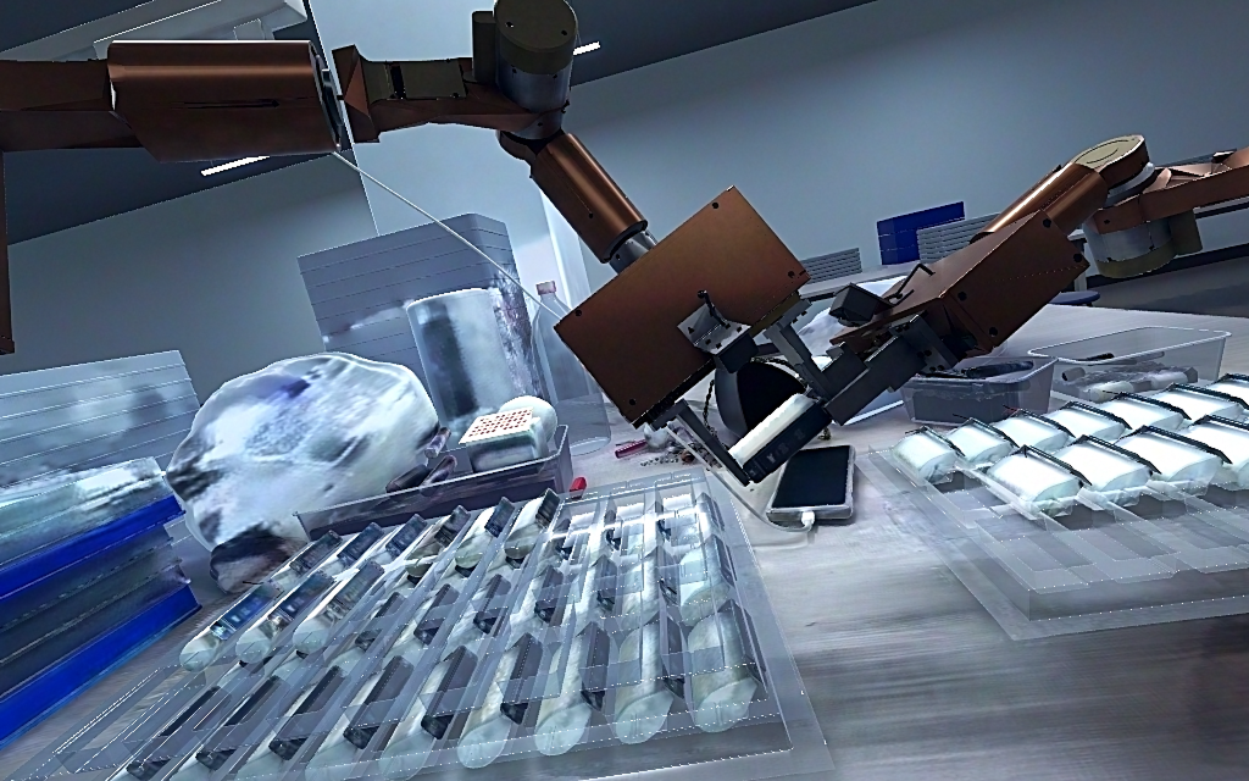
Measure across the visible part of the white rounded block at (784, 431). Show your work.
True span ~ 7.2 cm
Endpoints: (742, 468), (825, 397)
Span in pixels = sqrt((825 - 742)**2 + (468 - 397)**2) = 109 px
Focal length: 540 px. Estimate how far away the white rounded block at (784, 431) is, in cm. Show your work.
Depth = focal length * true span / span in pixels = 540 * 7.2 / 109 = 35.7 cm
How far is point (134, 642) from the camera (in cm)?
57.3
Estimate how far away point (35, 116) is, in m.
0.275
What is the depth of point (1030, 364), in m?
0.660
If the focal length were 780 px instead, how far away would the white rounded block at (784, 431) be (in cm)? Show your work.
Depth = focal length * true span / span in pixels = 780 * 7.2 / 109 = 51.5 cm
